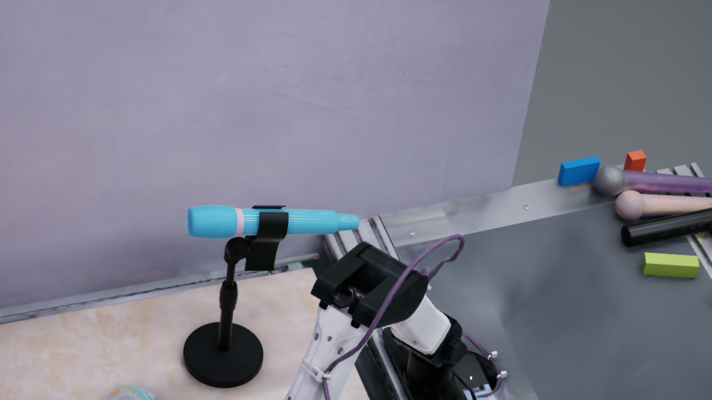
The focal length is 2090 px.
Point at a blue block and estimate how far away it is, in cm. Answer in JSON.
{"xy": [578, 174], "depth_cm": 320.3}
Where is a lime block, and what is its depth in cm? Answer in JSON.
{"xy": [689, 266], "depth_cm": 308.3}
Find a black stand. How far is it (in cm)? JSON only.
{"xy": [222, 348], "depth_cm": 288.6}
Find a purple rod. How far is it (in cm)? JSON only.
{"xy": [613, 180], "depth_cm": 317.3}
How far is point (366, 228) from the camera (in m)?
3.11
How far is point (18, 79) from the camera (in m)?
2.71
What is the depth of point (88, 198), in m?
2.90
